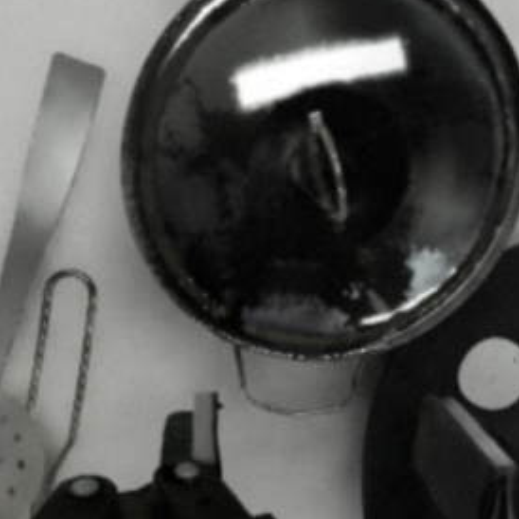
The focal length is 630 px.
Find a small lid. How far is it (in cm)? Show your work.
Location: (366, 209)
Endpoints: (183, 7), (461, 285)
Size in the image = sqrt((461 - 183)^2 + (285 - 7)^2) = 393 px
Physical size: about 9.5 cm
Distance from the camera = focal length * physical size / size in the image = 630 * 9.5 / 393 = 15.2 cm
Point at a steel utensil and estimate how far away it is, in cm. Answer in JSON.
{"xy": [44, 194], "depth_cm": 19.1}
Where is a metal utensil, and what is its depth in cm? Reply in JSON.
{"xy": [78, 394], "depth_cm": 21.2}
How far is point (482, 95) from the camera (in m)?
0.144
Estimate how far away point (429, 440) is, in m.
0.156
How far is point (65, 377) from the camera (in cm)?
21.3
